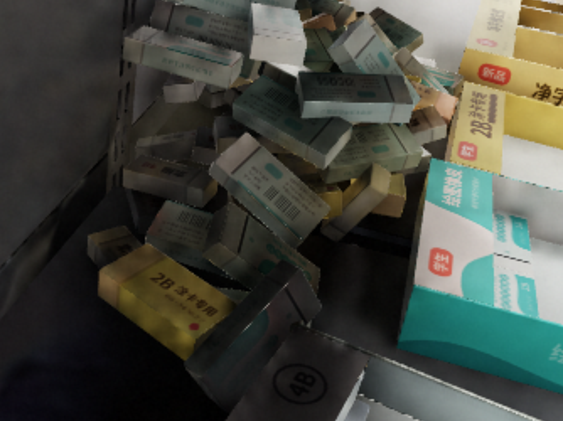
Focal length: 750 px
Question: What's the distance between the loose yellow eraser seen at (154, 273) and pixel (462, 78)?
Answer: about 29.9 cm

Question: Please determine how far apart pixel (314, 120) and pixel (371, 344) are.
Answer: about 10.6 cm

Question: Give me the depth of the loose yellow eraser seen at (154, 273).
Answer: about 30.4 cm

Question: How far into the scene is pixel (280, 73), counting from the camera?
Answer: about 37.6 cm

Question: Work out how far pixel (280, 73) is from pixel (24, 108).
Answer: about 13.8 cm

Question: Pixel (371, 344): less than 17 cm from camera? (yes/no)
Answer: no

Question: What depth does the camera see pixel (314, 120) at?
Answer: about 35.5 cm

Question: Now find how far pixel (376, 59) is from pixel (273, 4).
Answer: about 6.6 cm

